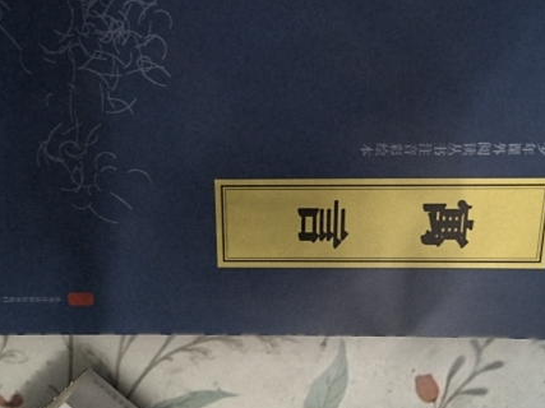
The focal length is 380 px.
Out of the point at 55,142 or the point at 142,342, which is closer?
the point at 55,142

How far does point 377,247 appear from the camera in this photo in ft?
0.355

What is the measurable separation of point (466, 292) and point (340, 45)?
77mm

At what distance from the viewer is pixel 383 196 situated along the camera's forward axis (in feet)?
0.342

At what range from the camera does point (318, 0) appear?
0.090m

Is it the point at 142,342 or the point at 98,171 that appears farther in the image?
the point at 142,342

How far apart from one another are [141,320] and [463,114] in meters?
0.106

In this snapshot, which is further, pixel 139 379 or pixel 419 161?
pixel 139 379

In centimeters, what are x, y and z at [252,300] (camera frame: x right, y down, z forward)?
(-0.6, 2.7, 11.3)

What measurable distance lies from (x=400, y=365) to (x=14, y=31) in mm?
150

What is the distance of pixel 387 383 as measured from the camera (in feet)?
0.441

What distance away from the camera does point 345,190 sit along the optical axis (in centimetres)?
10.4

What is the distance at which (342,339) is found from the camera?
0.426ft

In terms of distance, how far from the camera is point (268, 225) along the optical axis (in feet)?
0.350

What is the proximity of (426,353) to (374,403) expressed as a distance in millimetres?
25

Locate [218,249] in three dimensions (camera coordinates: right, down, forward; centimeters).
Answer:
(-1.5, 1.2, 10.9)

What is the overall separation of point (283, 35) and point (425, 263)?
0.073m

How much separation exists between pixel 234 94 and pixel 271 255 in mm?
45

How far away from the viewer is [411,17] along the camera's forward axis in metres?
0.091

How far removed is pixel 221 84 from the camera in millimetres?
96

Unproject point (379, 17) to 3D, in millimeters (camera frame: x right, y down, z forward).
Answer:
(26, -46, 91)
